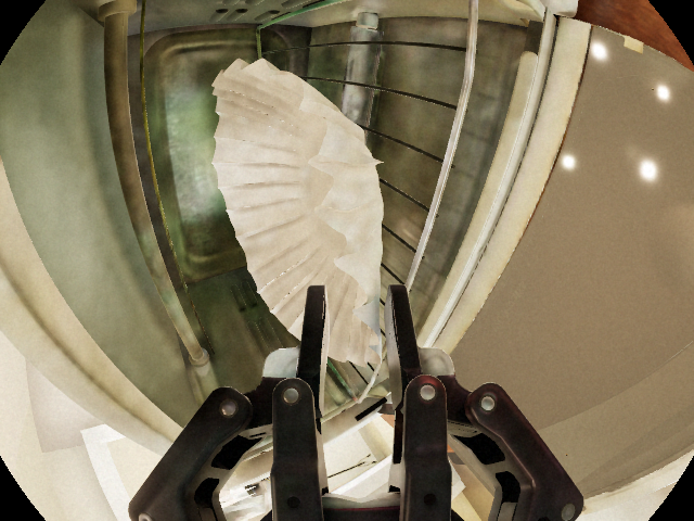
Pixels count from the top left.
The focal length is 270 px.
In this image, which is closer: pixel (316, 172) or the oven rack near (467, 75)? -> the oven rack near (467, 75)
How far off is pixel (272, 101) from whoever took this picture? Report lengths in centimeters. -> Estimated at 12.6 centimeters.
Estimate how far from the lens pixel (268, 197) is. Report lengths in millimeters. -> The camera is 186 millimeters from pixel (268, 197).
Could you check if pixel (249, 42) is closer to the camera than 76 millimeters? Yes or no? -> No.
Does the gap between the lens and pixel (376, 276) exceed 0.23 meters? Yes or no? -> No.
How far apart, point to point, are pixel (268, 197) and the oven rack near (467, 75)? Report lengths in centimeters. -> roughly 15.3 centimeters
